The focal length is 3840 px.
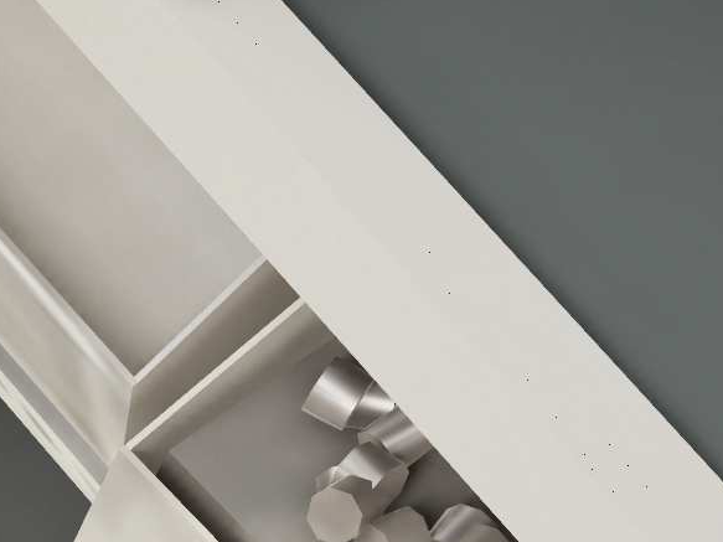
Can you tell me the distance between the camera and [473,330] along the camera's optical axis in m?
0.85

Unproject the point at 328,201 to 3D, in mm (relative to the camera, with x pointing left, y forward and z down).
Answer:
(8, 868, -16)

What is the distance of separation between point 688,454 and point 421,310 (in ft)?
0.23

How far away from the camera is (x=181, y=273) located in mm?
1145

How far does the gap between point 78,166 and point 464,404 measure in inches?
12.58

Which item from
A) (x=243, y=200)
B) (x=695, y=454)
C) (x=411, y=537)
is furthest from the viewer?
(x=411, y=537)

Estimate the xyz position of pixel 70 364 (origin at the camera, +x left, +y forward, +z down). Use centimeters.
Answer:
(8.2, 108.3, 2.6)

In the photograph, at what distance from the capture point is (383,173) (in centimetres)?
86.8

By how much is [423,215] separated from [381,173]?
0.01m

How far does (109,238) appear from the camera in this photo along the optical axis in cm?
114.8

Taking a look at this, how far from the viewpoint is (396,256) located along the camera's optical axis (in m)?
0.86

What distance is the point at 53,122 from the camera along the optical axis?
45.92 inches

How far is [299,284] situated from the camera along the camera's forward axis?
89.9 cm

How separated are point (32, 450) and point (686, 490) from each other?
0.64 meters

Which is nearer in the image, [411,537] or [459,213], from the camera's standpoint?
[459,213]

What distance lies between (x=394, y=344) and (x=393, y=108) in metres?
0.06

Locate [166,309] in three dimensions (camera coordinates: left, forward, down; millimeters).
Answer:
(58, 1138, 11)

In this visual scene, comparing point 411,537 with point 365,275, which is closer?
point 365,275

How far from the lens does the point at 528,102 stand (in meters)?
0.89

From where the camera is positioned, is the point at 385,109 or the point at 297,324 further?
the point at 297,324

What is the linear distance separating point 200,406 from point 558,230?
0.676 feet

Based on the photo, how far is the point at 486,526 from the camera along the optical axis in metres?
1.02

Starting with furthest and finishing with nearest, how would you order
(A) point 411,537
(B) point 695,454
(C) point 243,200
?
(A) point 411,537 → (C) point 243,200 → (B) point 695,454
